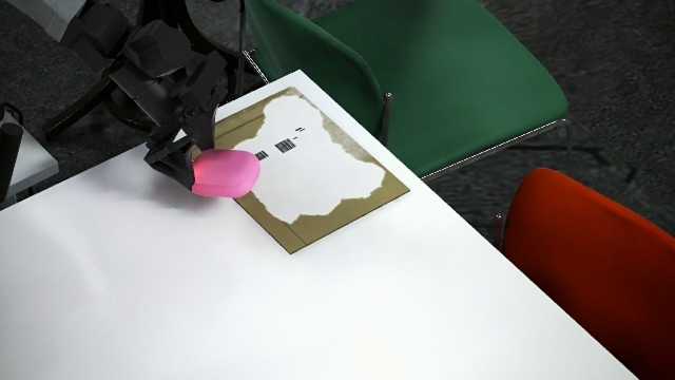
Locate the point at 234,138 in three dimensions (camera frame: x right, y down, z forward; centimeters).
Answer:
(-15.4, -7.7, 302.6)

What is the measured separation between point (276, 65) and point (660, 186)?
0.948 m

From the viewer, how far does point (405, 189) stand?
116.29 inches

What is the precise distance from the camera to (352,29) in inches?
144.91

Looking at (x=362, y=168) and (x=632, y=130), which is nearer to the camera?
(x=362, y=168)

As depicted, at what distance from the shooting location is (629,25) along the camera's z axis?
4379mm

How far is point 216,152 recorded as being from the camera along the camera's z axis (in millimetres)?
2863

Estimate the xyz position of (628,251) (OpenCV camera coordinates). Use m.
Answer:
(0.420, 0.089, 2.921)

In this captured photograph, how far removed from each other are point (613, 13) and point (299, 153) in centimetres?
158.6

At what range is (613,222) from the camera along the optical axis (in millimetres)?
2915

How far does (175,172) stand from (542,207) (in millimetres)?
547

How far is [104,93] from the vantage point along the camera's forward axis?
405.9cm

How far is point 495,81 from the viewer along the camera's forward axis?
3567mm

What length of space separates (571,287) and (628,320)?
0.104 m

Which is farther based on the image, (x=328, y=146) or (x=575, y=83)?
(x=575, y=83)

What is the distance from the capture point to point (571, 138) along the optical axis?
3.563m

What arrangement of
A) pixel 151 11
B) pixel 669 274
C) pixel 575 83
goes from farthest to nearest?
pixel 575 83 → pixel 151 11 → pixel 669 274
